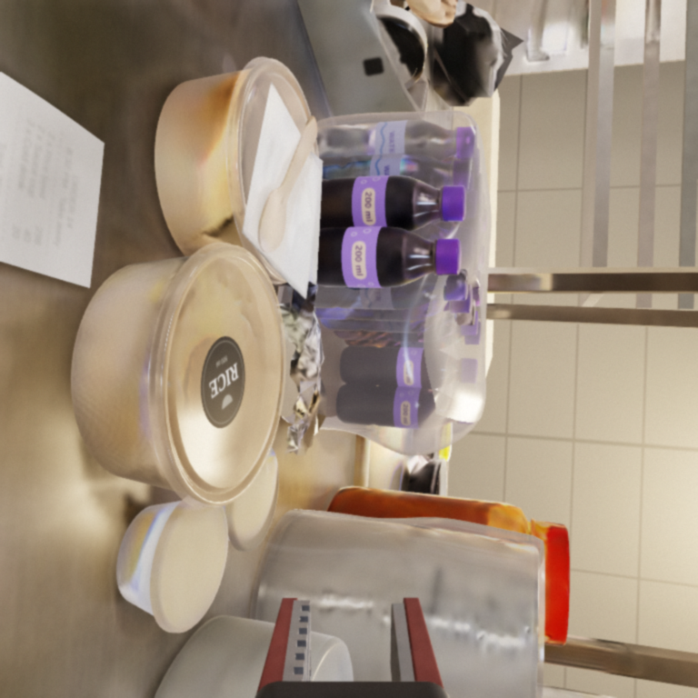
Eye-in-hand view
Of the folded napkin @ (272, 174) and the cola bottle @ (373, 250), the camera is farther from the cola bottle.
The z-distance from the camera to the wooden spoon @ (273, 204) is 0.37 m.
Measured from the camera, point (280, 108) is 0.38 m away.
